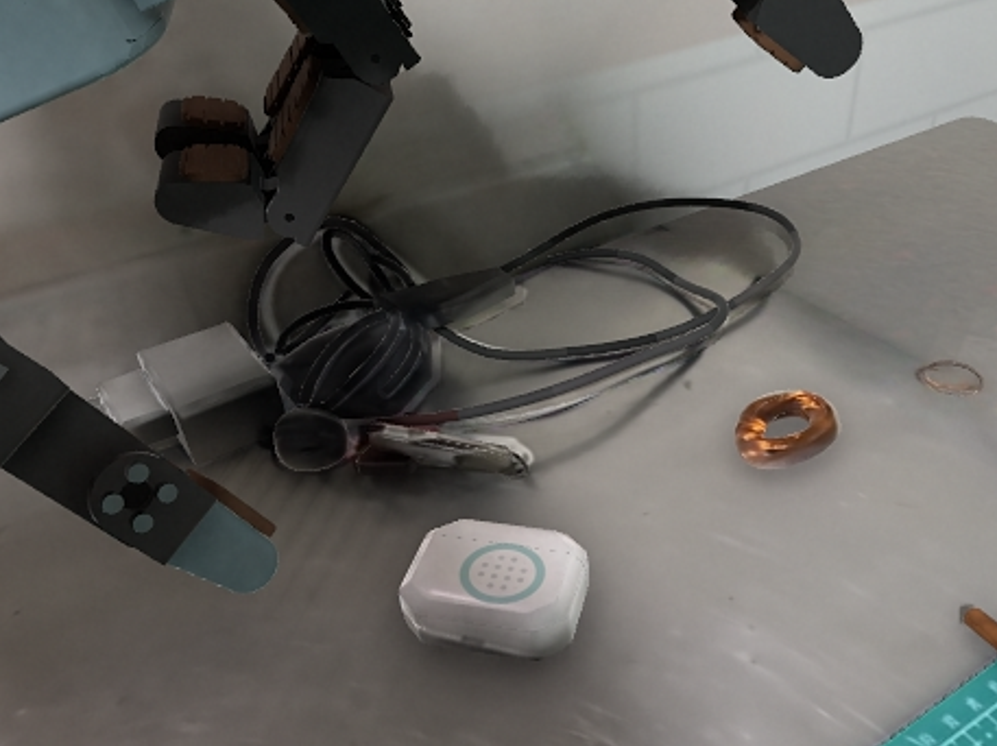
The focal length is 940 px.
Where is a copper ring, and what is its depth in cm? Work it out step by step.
Pixel: (827, 417)
Opposite edges: (735, 429), (839, 429)
Apparent size = 839 - 735 = 104 px
True size ≈ 3.9 cm
Distance from the camera = focal length × true size / apparent size = 940 × 3.9 / 104 = 35.2 cm
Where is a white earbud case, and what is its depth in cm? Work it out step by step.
Pixel: (529, 590)
Opposite edges: (406, 574), (584, 602)
Apparent size = √((584 - 406)² + (602 - 574)²) = 180 px
True size ≈ 5.5 cm
Distance from the camera = focal length × true size / apparent size = 940 × 5.5 / 180 = 28.7 cm
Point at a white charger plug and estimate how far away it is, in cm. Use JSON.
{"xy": [234, 393], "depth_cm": 35.0}
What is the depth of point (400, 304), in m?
0.398
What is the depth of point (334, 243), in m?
0.438
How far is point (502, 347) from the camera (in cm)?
41.6
